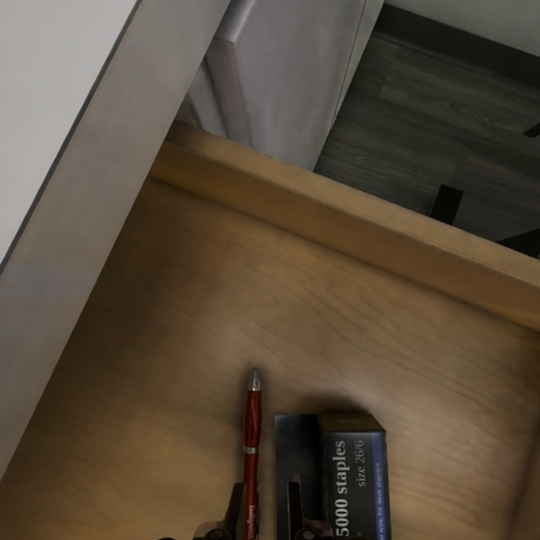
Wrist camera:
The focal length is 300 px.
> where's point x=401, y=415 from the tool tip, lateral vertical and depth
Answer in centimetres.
9.7 centimeters to the right, 2.8 centimeters up, 4.9 centimeters forward
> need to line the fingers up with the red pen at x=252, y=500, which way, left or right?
Left
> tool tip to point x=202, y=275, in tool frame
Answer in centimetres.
5.3 centimeters to the left, 13.2 centimeters up, 5.2 centimeters forward
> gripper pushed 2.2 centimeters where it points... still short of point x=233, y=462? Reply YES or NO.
YES
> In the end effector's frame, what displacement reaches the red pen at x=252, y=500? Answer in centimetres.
1.1 centimeters to the left, 2.3 centimeters down, 3.8 centimeters forward
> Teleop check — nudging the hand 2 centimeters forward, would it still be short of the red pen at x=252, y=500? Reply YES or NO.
YES
